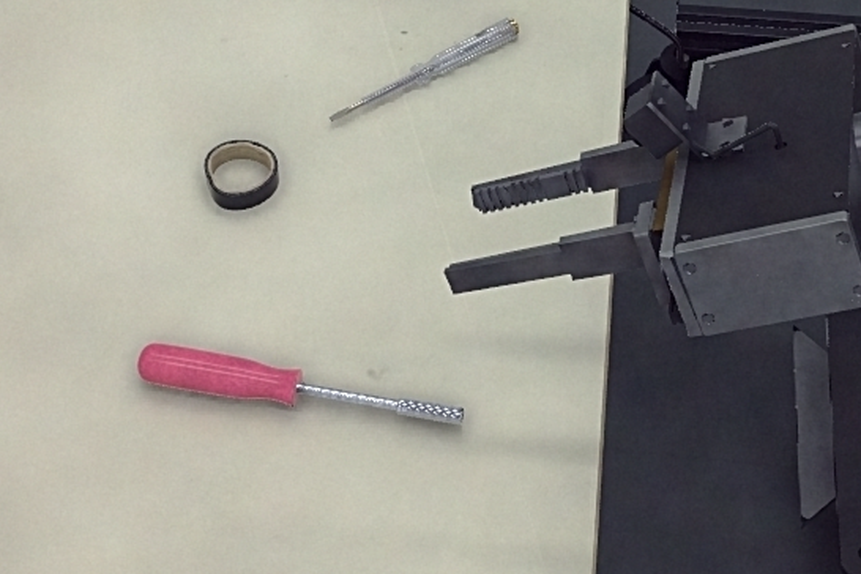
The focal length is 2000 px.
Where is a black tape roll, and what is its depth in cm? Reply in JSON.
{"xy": [257, 155], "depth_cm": 114.9}
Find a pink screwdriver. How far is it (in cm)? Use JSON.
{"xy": [185, 366], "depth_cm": 103.7}
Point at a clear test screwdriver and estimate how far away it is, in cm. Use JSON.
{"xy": [465, 52], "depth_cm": 119.8}
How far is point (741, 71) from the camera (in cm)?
90.4
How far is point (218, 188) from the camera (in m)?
1.124
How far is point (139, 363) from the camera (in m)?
1.042
